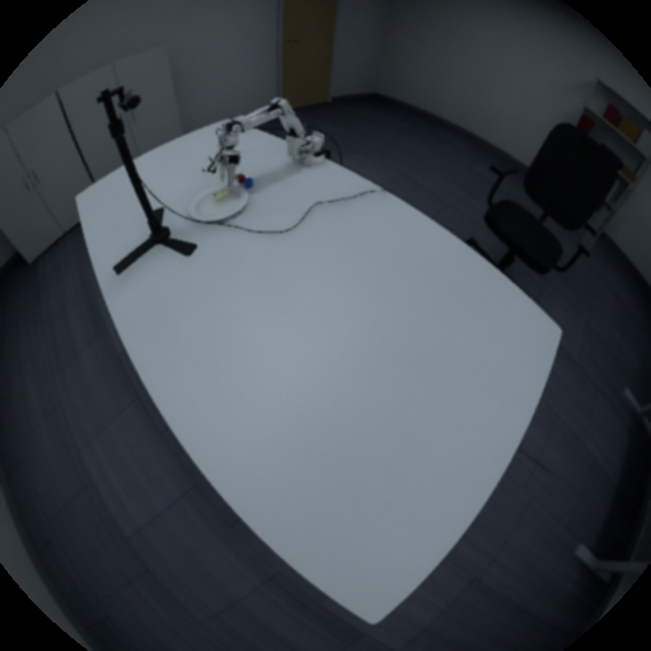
Estimate the camera's range to the white plate at (228, 206).
In this image, the depth of the white plate at (228, 206) is roughly 0.672 m.
please estimate depth for point (17, 378)
The camera is separated from point (17, 378) by 0.988 m.
How far is point (327, 237) from where the picture was taken?
In camera coordinates, point (327, 237) has a depth of 0.632 m.
